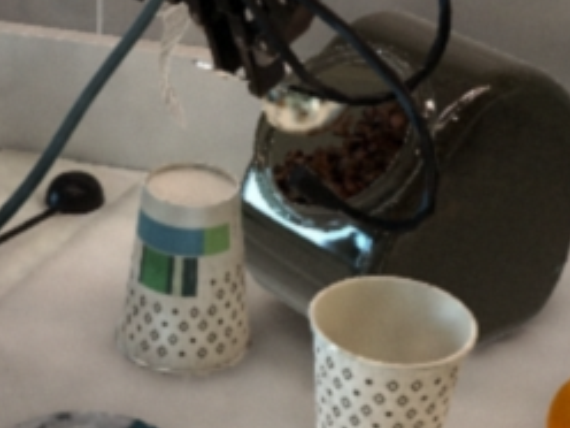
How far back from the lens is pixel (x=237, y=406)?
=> ~889 mm.
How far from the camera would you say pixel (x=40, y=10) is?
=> ~1122 mm.
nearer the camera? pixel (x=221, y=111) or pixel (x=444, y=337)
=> Pixel (x=444, y=337).
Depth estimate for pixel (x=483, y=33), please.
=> ~1073 mm.
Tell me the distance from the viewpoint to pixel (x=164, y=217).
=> ~876 mm.
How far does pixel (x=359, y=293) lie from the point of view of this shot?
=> ~813 mm.
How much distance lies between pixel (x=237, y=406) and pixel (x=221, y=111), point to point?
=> ~300 mm.
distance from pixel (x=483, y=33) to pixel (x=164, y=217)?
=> ~321 mm.
